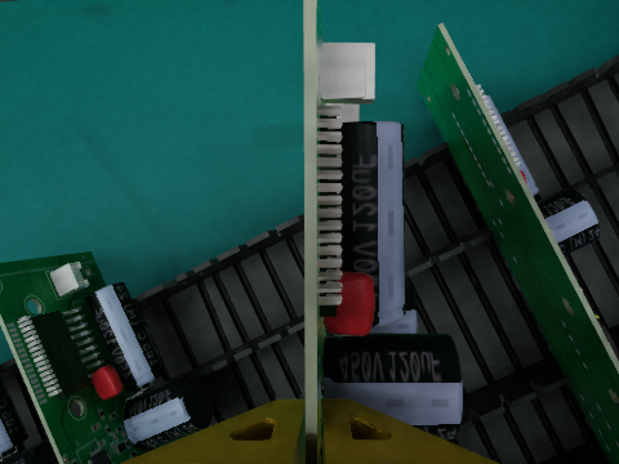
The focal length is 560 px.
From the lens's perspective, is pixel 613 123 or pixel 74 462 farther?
pixel 613 123

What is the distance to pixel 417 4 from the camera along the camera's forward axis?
9.95 inches

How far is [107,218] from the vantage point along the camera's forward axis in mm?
271

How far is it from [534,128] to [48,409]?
0.213 metres

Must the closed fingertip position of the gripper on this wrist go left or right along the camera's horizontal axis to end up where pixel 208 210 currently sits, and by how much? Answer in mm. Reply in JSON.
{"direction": "left", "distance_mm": 48}

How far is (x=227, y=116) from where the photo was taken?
26.4cm

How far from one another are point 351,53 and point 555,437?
202 millimetres

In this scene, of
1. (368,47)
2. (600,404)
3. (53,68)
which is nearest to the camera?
(368,47)

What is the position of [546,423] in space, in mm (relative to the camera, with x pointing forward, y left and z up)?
(233, -99, -80)

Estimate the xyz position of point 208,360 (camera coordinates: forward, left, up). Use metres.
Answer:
(0.253, 0.045, -0.057)

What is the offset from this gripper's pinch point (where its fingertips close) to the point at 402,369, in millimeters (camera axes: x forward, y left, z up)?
(17, -17, 5)

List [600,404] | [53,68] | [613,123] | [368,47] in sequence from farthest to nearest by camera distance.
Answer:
[53,68], [613,123], [600,404], [368,47]

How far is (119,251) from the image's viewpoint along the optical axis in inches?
10.61

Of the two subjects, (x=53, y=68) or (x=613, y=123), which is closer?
(x=613, y=123)

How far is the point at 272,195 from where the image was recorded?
10.23 inches

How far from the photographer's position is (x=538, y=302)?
20.0 cm

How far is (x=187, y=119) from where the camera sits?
267 mm

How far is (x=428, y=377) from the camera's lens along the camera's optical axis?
10.6 cm

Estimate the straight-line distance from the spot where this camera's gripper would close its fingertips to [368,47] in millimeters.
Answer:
64

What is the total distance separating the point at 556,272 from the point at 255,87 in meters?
0.159

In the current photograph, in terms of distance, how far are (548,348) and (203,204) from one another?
0.540ft

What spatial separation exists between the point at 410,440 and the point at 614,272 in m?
0.195

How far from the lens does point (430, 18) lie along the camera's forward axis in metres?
0.252

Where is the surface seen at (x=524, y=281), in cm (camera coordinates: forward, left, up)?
(20.5, -7.9, -1.8)

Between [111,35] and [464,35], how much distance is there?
0.165 meters

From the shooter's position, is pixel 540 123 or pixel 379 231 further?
pixel 540 123

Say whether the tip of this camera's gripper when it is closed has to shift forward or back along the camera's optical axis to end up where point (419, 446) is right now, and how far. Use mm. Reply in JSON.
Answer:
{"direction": "back", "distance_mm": 20}
